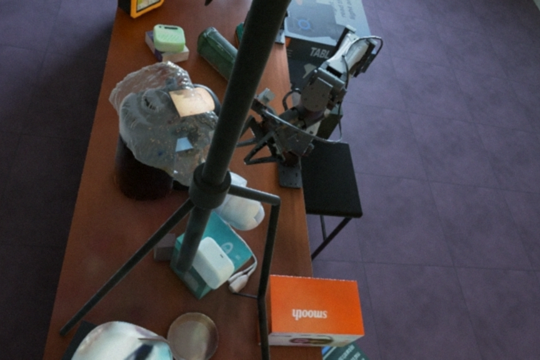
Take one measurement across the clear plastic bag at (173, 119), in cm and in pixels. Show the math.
True size ≈ 18.7 cm
Edge pixels: (130, 149), (203, 99)
Size in pixels = √((203 − 130)² + (149 − 99)²) = 88 px
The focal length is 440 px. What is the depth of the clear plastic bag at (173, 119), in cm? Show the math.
Depth = focal length × true size ÷ size in pixels = 440 × 18.7 ÷ 88 = 93.5 cm
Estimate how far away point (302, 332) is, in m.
0.94
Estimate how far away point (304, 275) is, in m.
1.14
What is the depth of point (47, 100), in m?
2.35
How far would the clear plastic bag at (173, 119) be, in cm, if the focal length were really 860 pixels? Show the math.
Depth = focal length × true size ÷ size in pixels = 860 × 18.7 ÷ 88 = 182.8 cm
